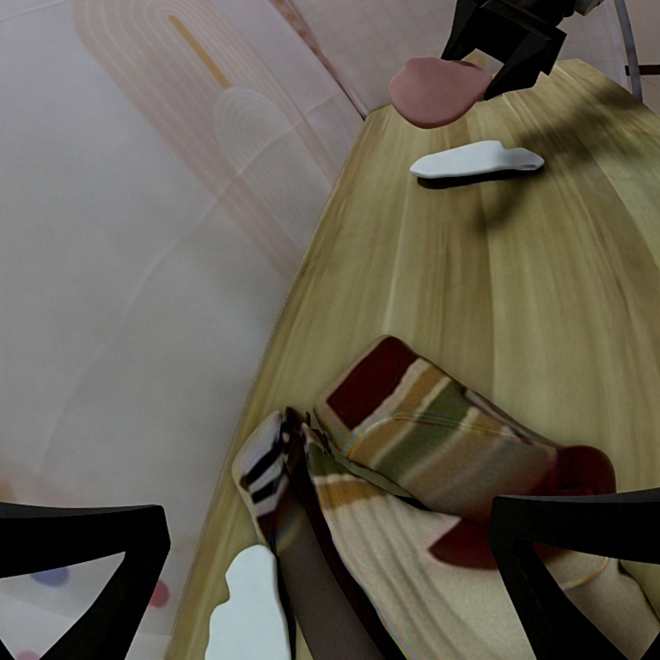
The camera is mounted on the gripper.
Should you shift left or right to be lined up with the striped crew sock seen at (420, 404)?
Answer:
right
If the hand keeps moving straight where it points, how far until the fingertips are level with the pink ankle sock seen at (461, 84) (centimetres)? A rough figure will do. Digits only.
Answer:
12
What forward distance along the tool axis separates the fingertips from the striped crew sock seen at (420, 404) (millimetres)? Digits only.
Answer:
129
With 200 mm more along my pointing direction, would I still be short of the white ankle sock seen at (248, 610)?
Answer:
Nope
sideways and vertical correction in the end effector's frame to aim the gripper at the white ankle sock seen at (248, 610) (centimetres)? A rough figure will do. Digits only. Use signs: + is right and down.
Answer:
-5, 14
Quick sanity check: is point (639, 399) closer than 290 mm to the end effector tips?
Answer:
Yep
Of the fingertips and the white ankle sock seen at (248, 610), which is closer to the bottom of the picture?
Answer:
The white ankle sock seen at (248, 610)
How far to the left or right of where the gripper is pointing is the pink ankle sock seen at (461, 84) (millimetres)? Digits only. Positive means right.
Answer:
104
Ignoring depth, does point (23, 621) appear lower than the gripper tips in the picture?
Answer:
Yep
